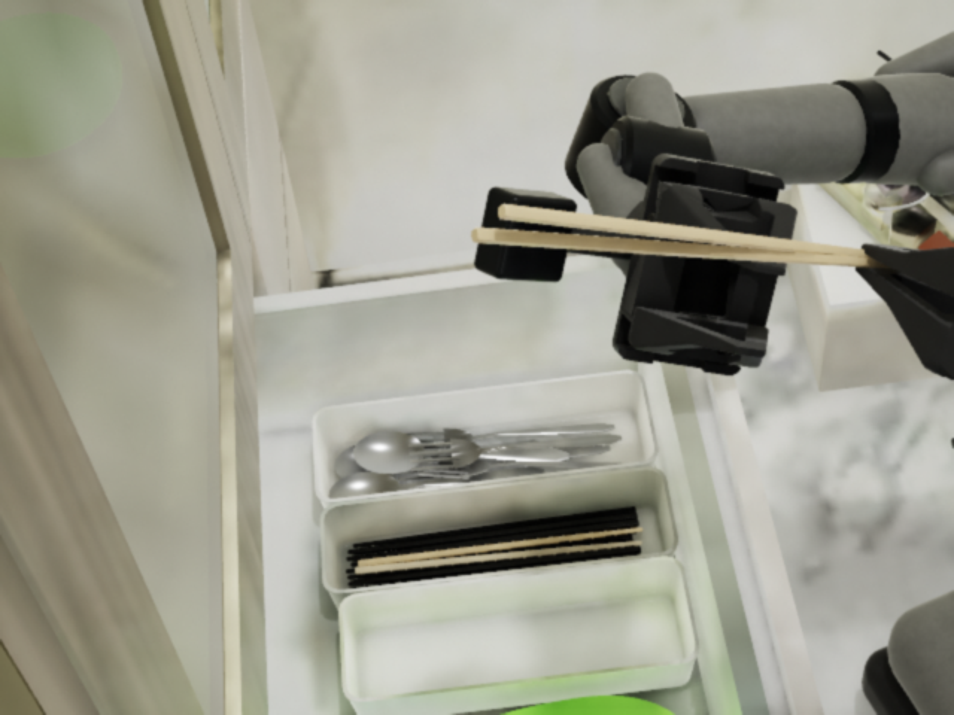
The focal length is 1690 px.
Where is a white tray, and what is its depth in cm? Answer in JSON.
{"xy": [410, 672], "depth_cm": 130.0}
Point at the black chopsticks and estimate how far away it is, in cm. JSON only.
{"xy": [465, 569], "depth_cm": 134.4}
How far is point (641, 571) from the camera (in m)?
1.299
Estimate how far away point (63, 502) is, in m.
0.617
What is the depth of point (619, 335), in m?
0.837
